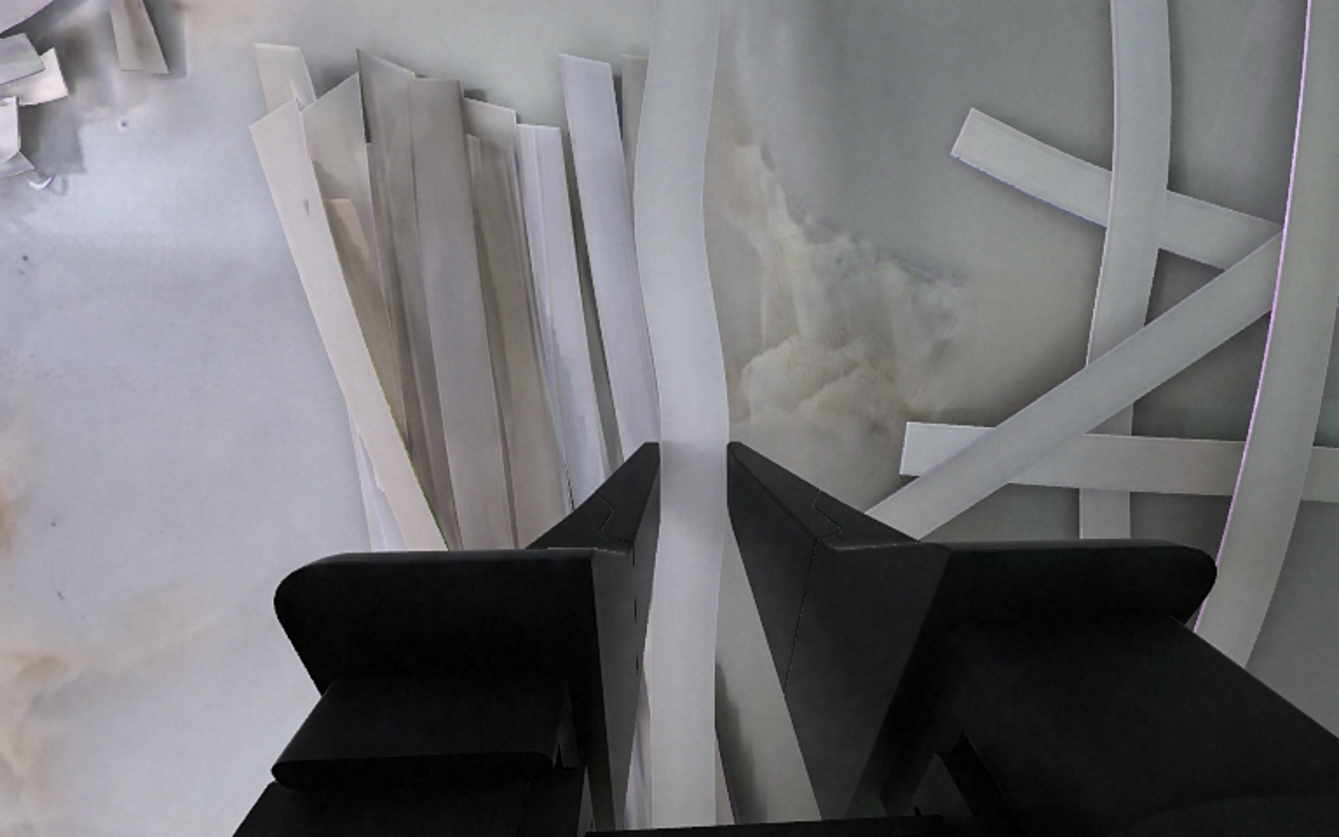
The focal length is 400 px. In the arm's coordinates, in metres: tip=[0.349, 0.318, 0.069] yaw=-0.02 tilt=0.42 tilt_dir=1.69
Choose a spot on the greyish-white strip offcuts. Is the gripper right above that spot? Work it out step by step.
Greyish-white strip offcuts: at (124, 16)
Where the gripper would land: (685, 446)
Error right in the image: about -0.210 m
Error up in the image: about 0.162 m
Image right, in the arm's axes = (cos(yaw), sin(yaw)) = (cos(-0.02), sin(-0.02)) = (1.000, -0.020)
Image up, in the arm's axes = (-sin(yaw), cos(yaw)) = (0.020, 1.000)
Move = error right * image right + error up * image up = -0.210 * (1.000, -0.020) + 0.162 * (0.020, 1.000) = (-0.207, 0.166) m
Goal = tip + move = (0.349, 0.318) + (-0.207, 0.166) = (0.142, 0.484) m
Distance to move = sqrt((-0.207)^2 + 0.166^2) = 0.265 m
Lined up (within 0.02 m)? 0.265 >= 0.02, so no
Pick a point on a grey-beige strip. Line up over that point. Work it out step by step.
Grey-beige strip: at (525, 455)
Where the gripper would land: (685, 446)
Error right in the image: about -0.057 m
Error up in the image: about -0.002 m
Image right, in the arm's axes = (cos(yaw), sin(yaw)) = (cos(-0.02), sin(-0.02)) = (1.000, -0.020)
Image up, in the arm's axes = (-sin(yaw), cos(yaw)) = (0.020, 1.000)
Move = error right * image right + error up * image up = -0.057 * (1.000, -0.020) + (-0.002) * (0.020, 1.000) = (-0.057, -0.001) m
Goal = tip + move = (0.349, 0.318) + (-0.057, -0.001) = (0.292, 0.317) m
Distance to move = sqrt((-0.057)^2 + (-0.001)^2) = 0.057 m
Lined up before the move (within 0.02 m)? 0.057 >= 0.02, so no
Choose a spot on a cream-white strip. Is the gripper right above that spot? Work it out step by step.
Cream-white strip: at (333, 313)
Where the gripper would land: (685, 446)
Error right in the image: about -0.121 m
Error up in the image: about 0.048 m
Image right, in the arm's axes = (cos(yaw), sin(yaw)) = (cos(-0.02), sin(-0.02)) = (1.000, -0.020)
Image up, in the arm's axes = (-sin(yaw), cos(yaw)) = (0.020, 1.000)
Move = error right * image right + error up * image up = -0.121 * (1.000, -0.020) + 0.048 * (0.020, 1.000) = (-0.120, 0.050) m
Goal = tip + move = (0.349, 0.318) + (-0.120, 0.050) = (0.229, 0.368) m
Distance to move = sqrt((-0.120)^2 + 0.050^2) = 0.130 m
Lined up (within 0.02 m)? 0.130 >= 0.02, so no
